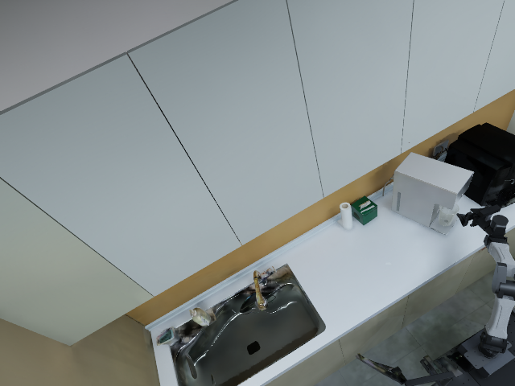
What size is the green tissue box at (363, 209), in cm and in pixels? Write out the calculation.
Real size: about 15.9 cm
Edges: (355, 201), (373, 219)
Apparent size = sqrt((373 - 355)^2 + (219 - 201)^2) = 25 px
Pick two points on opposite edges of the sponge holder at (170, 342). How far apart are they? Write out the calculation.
Real size: about 13.7 cm
Edges: (157, 345), (177, 332)
Apparent size = sqrt((177 - 157)^2 + (345 - 332)^2) = 24 px
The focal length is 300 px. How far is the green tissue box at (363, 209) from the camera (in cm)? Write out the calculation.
Distance from the camera = focal length * real size / apparent size = 300 * 15.9 / 25 = 190.8 cm
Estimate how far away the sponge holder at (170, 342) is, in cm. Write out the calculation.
Distance from the camera = focal length * real size / apparent size = 300 * 13.7 / 24 = 171.2 cm
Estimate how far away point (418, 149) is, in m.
1.933
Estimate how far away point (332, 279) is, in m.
1.742
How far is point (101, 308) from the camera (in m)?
1.120
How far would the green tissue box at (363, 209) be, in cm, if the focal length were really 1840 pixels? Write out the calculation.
Distance from the camera = focal length * real size / apparent size = 1840 * 15.9 / 25 = 1170.2 cm
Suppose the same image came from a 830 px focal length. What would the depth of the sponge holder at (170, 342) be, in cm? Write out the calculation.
Distance from the camera = focal length * real size / apparent size = 830 * 13.7 / 24 = 473.8 cm
